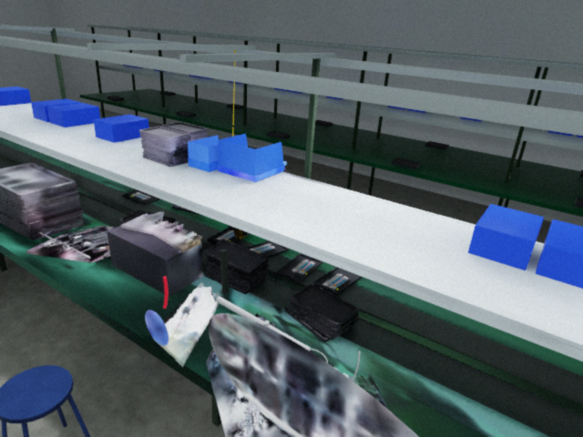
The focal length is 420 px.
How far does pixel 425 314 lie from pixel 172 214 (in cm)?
173.4

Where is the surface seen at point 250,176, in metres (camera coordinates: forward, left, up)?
(2.146, 0.208, 0.218)

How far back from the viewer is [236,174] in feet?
7.22

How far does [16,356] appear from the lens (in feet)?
8.47

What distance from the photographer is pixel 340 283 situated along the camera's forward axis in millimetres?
2143

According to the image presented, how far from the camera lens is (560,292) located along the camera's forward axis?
1.37 m

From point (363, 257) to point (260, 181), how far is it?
861 mm

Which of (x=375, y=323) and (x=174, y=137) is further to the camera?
(x=174, y=137)

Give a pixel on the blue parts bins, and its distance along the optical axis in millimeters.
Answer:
[200,149], 2238 millimeters

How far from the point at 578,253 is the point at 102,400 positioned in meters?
2.39

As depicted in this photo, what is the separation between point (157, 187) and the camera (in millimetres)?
2015

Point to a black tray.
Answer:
[237, 257]

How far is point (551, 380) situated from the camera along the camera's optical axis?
1627 millimetres

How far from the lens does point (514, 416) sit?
1457 millimetres

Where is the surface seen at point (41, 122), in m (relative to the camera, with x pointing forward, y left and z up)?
(3.067, 1.837, 0.706)

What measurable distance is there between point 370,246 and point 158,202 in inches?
74.24

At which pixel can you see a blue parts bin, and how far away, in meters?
(271, 159), 2.210 meters

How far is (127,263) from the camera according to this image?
2.09 m

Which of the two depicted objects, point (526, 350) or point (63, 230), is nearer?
point (526, 350)

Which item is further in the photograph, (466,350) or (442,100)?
(466,350)
